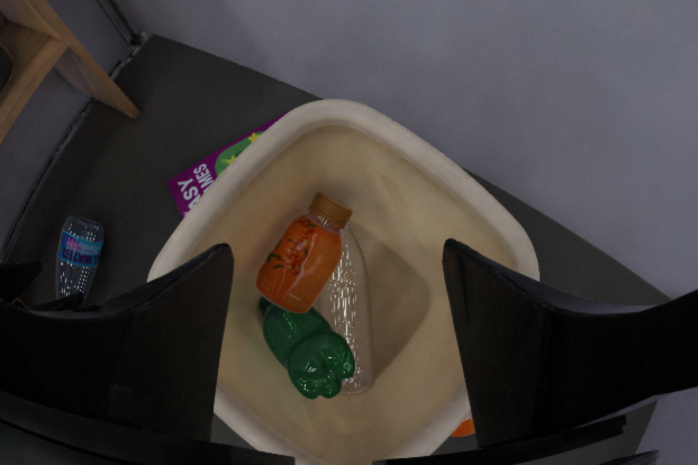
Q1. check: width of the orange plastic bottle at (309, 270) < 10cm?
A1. yes

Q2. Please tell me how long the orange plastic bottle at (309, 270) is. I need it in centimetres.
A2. It's about 10.1cm long.

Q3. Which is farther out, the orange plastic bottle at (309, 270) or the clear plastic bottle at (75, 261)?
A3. Looks like the clear plastic bottle.

